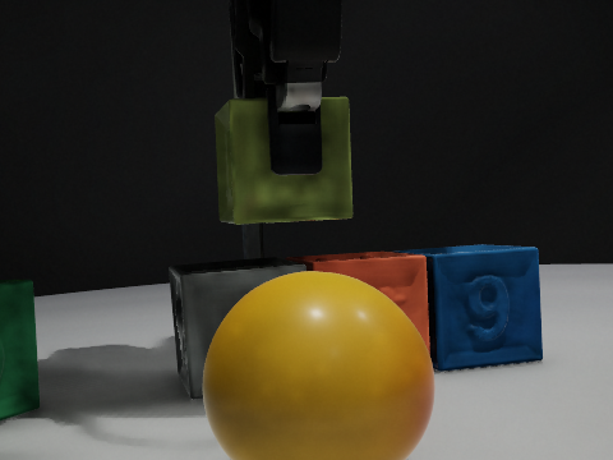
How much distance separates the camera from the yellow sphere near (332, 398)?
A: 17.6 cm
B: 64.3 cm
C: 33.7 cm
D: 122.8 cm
A
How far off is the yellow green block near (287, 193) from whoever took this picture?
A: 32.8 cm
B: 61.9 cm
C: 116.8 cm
A
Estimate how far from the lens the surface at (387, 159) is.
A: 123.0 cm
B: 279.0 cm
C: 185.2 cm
A
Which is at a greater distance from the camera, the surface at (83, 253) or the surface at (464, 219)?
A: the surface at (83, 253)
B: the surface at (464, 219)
B
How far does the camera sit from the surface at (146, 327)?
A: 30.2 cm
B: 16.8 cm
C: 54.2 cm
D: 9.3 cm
C
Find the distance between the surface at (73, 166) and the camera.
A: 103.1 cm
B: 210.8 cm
A
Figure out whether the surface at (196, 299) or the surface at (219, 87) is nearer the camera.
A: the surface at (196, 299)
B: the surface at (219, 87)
A
